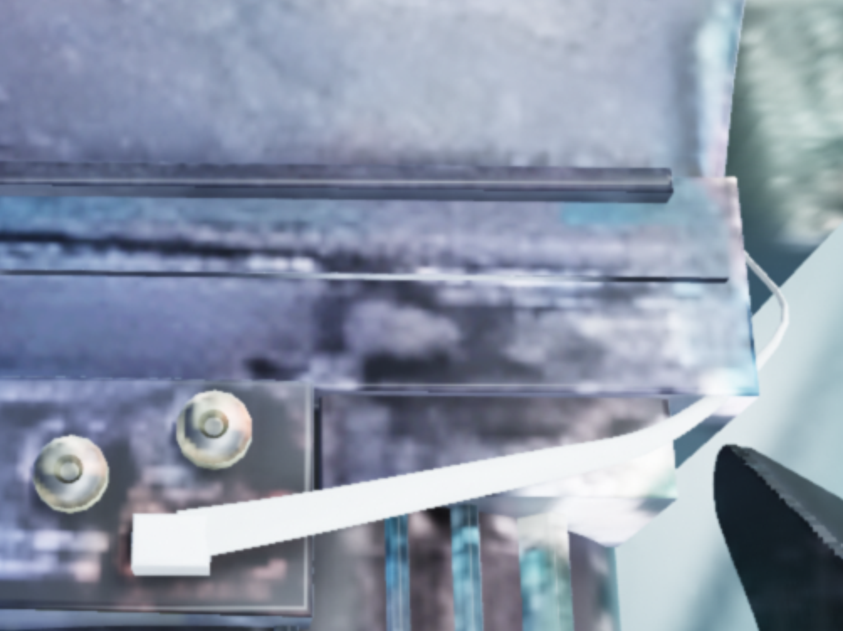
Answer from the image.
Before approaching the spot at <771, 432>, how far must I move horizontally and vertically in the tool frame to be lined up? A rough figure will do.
right: 7 cm, then down: 3 cm
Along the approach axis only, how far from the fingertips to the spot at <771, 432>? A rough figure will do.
around 6 cm
